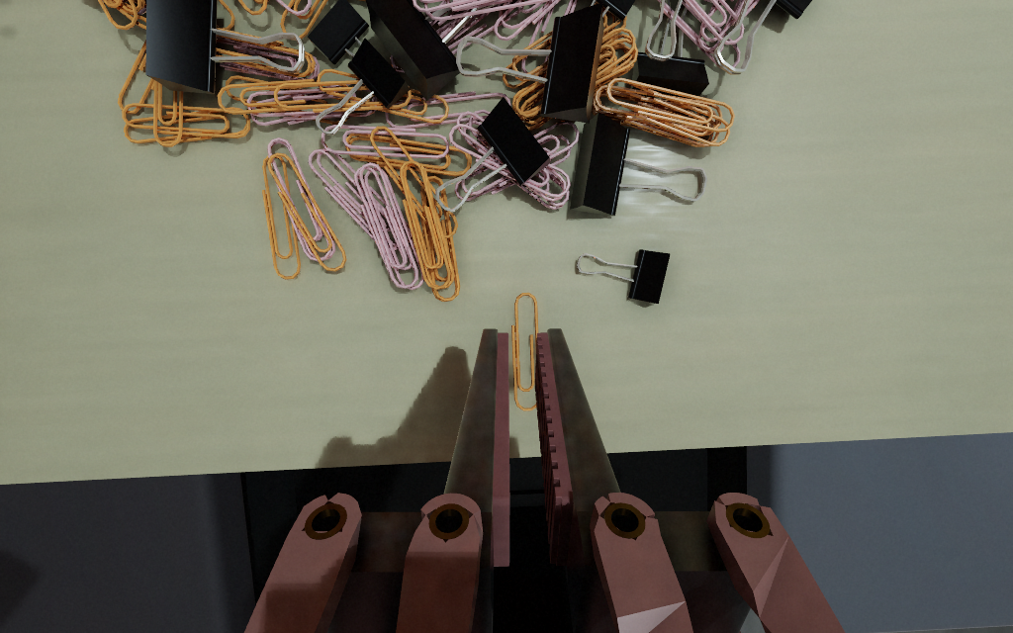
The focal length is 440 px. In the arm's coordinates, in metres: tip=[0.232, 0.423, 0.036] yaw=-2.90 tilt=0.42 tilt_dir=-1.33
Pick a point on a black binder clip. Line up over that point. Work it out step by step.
Black binder clip: at (384, 79)
Going straight down, the gripper lands at: (517, 340)
Error right in the picture ≈ -0.047 m
Error up in the picture ≈ 0.093 m
Picture right, in the arm's axes = (cos(yaw), sin(yaw)) = (cos(-2.90), sin(-2.90)) = (-0.971, -0.239)
Picture up, in the arm's axes = (-sin(yaw), cos(yaw)) = (0.239, -0.971)
Move = error right × picture right + error up × picture up = -0.047 × (-0.971, -0.239) + 0.093 × (0.239, -0.971) = (0.068, -0.079) m
New position = tip + move = (0.232, 0.423) + (0.068, -0.079) = (0.300, 0.344) m
Length of the move = √(0.068² + (-0.079)²) = 0.104 m
Lined up already (within 0.02 m)? 0.104 ≥ 0.02, so no
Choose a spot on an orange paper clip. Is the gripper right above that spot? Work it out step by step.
Orange paper clip: at (515, 363)
Going straight down, the gripper lands at: (517, 340)
Error right in the picture ≈ -0.001 m
Error up in the picture ≈ -0.009 m
Picture right, in the arm's axes = (cos(yaw), sin(yaw)) = (cos(-2.90), sin(-2.90)) = (-0.971, -0.239)
Picture up, in the arm's axes = (-sin(yaw), cos(yaw)) = (0.239, -0.971)
Move = error right × picture right + error up × picture up = -0.001 × (-0.971, -0.239) + (-0.009) × (0.239, -0.971) = (-0.001, 0.009) m
New position = tip + move = (0.232, 0.423) + (-0.001, 0.009) = (0.231, 0.432) m
Length of the move = √((-0.001)² + 0.009²) = 0.009 m
Lined up (within 0.02 m)? 0.009 < 0.02, so yes
